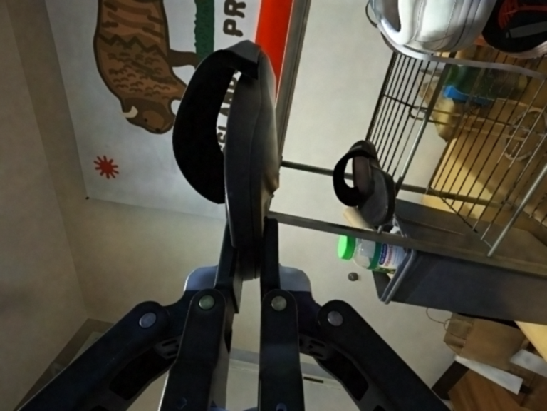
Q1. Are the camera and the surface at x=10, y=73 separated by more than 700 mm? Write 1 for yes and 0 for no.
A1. 1

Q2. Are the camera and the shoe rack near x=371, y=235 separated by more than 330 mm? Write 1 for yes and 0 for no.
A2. 1

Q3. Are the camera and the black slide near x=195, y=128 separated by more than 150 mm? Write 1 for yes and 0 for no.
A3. 1

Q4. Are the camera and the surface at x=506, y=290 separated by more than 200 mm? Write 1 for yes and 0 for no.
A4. 1

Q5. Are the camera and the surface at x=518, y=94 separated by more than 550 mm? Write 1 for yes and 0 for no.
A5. 1

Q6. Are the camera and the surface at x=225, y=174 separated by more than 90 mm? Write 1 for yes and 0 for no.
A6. 1

